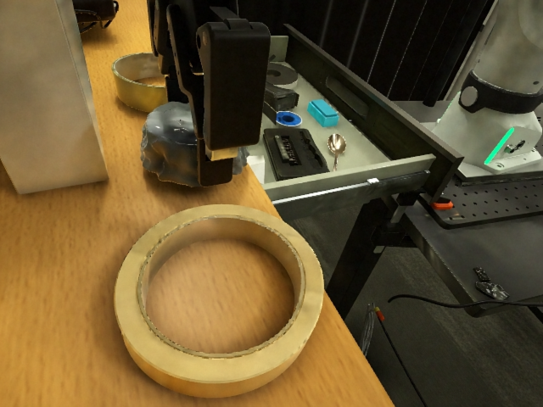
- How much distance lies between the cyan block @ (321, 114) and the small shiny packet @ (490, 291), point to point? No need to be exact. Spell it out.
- Forty centimetres
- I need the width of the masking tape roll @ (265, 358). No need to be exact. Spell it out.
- Ten centimetres
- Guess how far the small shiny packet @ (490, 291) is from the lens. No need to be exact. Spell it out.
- Forty-eight centimetres
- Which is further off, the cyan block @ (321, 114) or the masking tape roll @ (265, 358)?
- The cyan block
